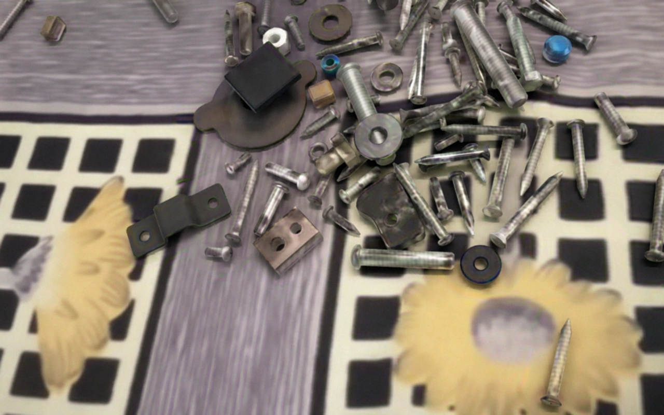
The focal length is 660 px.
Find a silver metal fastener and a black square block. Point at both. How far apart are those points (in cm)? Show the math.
Silver metal fastener: pixel (396, 258), depth: about 19.9 cm
Black square block: pixel (267, 61), depth: about 22.4 cm
Difference in the image plane: about 7.6 cm
Depth difference = 22.4 - 19.9 = 2.5 cm
Straight-line distance = sqrt(difference in the image plane^2 + depth difference^2) = sqrt(7.6^2 + 2.5^2) = 8.0 cm
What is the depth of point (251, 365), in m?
0.20
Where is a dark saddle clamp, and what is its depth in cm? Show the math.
Pixel: (173, 218)
Opposite edges: (129, 240), (225, 194)
Size in the image = sqrt((225 - 129)^2 + (240 - 194)^2) = 106 px
Physical size: about 3.6 cm
Distance = focal length * physical size / size in the image = 660 * 3.6 / 106 = 22.4 cm
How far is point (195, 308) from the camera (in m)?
0.21
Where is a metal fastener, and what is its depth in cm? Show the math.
Pixel: (579, 141)
Opposite edges: (575, 118), (578, 190)
Size in the image = sqrt((578 - 575)^2 + (190 - 118)^2) = 72 px
Physical size: about 2.3 cm
Distance = focal length * physical size / size in the image = 660 * 2.3 / 72 = 21.1 cm
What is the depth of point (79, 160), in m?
0.24
